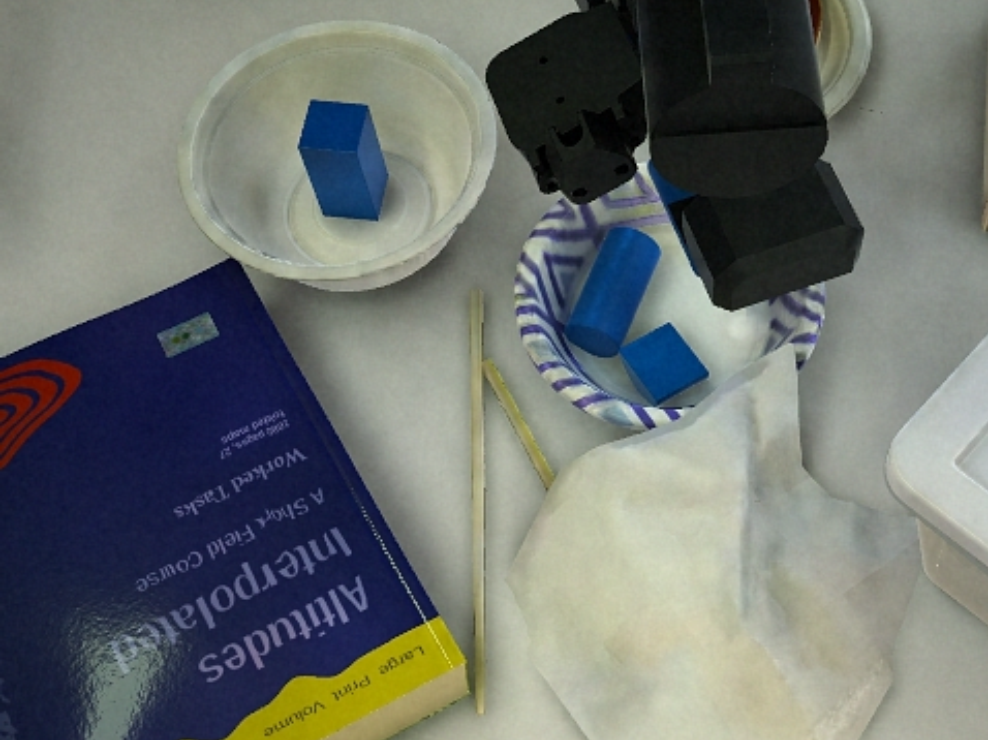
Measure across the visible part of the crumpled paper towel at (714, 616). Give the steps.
Physical size ≈ 17.0 cm
Edges: (572, 716), (869, 508)
Apparent size = √((869 - 572)² + (716 - 508)²) = 363 px
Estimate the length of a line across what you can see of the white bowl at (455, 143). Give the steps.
Physical size ≈ 15.5 cm
Edges: (193, 103), (479, 198)
Apparent size = √((479 - 193)² + (198 - 103)²) = 301 px
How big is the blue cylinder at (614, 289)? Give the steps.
Physical size ≈ 6.5 cm
Edges: (587, 351), (640, 231)
Apparent size = √((640 - 587)² + (351 - 231)²) = 131 px
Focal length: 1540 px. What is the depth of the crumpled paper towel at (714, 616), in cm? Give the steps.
Depth = focal length × physical size / apparent size = 1540 × 17.0 / 363 = 72.1 cm
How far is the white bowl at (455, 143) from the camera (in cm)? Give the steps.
Depth = focal length × physical size / apparent size = 1540 × 15.5 / 301 = 79.3 cm
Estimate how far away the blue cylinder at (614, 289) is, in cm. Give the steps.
Depth = focal length × physical size / apparent size = 1540 × 6.5 / 131 = 76.4 cm
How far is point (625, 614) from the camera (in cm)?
68.8
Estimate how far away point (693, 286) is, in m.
0.78
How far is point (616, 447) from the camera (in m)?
0.70
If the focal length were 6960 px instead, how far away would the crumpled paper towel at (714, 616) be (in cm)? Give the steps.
Depth = focal length × physical size / apparent size = 6960 × 17.0 / 363 = 326.0 cm
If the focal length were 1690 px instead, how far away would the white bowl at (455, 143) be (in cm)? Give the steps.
Depth = focal length × physical size / apparent size = 1690 × 15.5 / 301 = 87.0 cm
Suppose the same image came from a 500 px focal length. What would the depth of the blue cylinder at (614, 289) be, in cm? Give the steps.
Depth = focal length × physical size / apparent size = 500 × 6.5 / 131 = 24.8 cm
